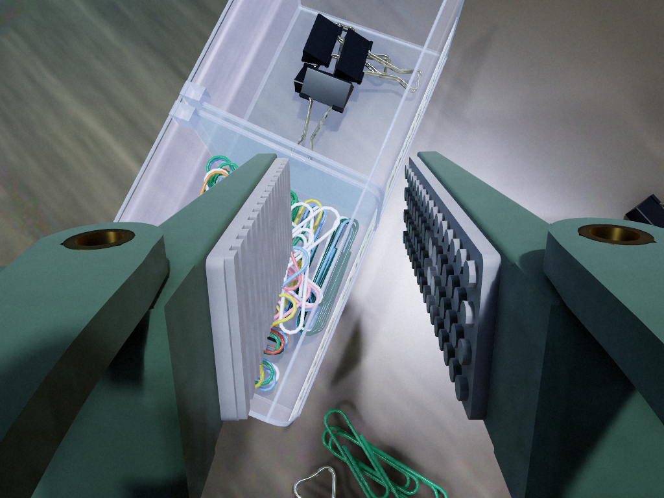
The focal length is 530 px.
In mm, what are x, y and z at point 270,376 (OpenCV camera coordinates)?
(-22, 46, 189)

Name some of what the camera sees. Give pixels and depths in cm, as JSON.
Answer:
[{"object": "binder clip", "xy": [322, 47], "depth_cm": 22.1}, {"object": "green paper clip", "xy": [332, 437], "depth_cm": 19.2}]

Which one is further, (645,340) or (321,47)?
(321,47)

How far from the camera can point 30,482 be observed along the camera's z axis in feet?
0.08

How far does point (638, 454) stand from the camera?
4.7 cm

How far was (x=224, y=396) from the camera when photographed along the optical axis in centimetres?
6.3

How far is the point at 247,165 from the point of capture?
0.11m

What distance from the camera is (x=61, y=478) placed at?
49 millimetres

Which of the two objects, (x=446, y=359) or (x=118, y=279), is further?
(x=446, y=359)

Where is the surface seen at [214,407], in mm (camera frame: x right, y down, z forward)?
(-14, 18, 61)

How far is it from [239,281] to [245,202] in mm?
23

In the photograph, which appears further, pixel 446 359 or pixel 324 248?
pixel 324 248

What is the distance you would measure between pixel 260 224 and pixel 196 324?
28 mm

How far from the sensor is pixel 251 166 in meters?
0.10

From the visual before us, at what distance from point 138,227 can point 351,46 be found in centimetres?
18.6

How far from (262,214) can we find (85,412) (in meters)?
0.04

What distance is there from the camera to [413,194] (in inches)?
4.48

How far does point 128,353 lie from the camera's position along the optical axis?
1.76 inches
